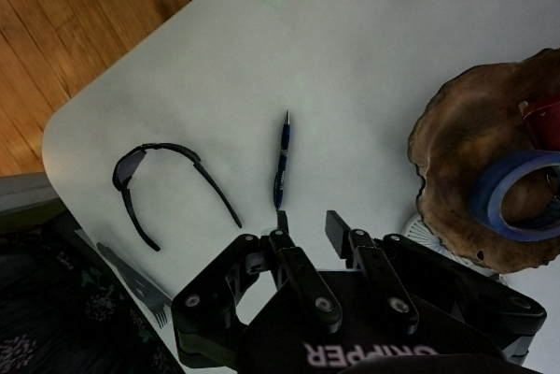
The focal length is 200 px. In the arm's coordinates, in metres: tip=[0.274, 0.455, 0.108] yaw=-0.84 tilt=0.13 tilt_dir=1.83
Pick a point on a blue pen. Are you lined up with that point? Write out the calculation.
Blue pen: pixel (276, 194)
Spot straight below the gripper: (299, 188)
Offset right in the image ≈ -0.034 m
Offset up in the image ≈ -0.006 m
Image right, in the arm's axes = (cos(yaw), sin(yaw)) = (cos(-0.84), sin(-0.84)) = (0.667, -0.745)
Image up, in the arm's axes = (-sin(yaw), cos(yaw)) = (0.745, 0.667)
Move = offset right × image right + offset up × image up = -0.034 × (0.667, -0.745) + (-0.006) × (0.745, 0.667) = (-0.027, 0.021) m
Target = tip + move = (0.274, 0.455) + (-0.027, 0.021) = (0.247, 0.476) m
Length of the move = √((-0.027)² + 0.021²) = 0.034 m
Lined up (within 0.02 m)? 0.034 ≥ 0.02, so no
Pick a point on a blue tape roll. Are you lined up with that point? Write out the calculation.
Blue tape roll: pixel (544, 225)
Spot straight below the gripper: (299, 188)
Offset right in the image ≈ 0.259 m
Offset up in the image ≈ -0.021 m
Image right, in the arm's axes = (cos(yaw), sin(yaw)) = (cos(-0.84), sin(-0.84)) = (0.667, -0.745)
Image up, in the arm's axes = (-sin(yaw), cos(yaw)) = (0.745, 0.667)
Move = offset right × image right + offset up × image up = 0.259 × (0.667, -0.745) + (-0.021) × (0.745, 0.667) = (0.157, -0.207) m
Target = tip + move = (0.274, 0.455) + (0.157, -0.207) = (0.431, 0.248) m
Length of the move = √(0.157² + (-0.207)²) = 0.260 m
Lined up (within 0.02 m)? 0.260 ≥ 0.02, so no
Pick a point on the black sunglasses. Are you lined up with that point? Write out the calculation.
Black sunglasses: pixel (123, 176)
Spot straight below the gripper: (299, 188)
Offset right in the image ≈ -0.264 m
Offset up in the image ≈ 0.017 m
Image right, in the arm's axes = (cos(yaw), sin(yaw)) = (cos(-0.84), sin(-0.84)) = (0.667, -0.745)
Image up, in the arm's axes = (-sin(yaw), cos(yaw)) = (0.745, 0.667)
Move = offset right × image right + offset up × image up = -0.264 × (0.667, -0.745) + 0.017 × (0.745, 0.667) = (-0.163, 0.208) m
Target = tip + move = (0.274, 0.455) + (-0.163, 0.208) = (0.111, 0.663) m
Length of the move = √((-0.163)² + 0.208²) = 0.264 m
Lined up (within 0.02 m)? 0.264 ≥ 0.02, so no
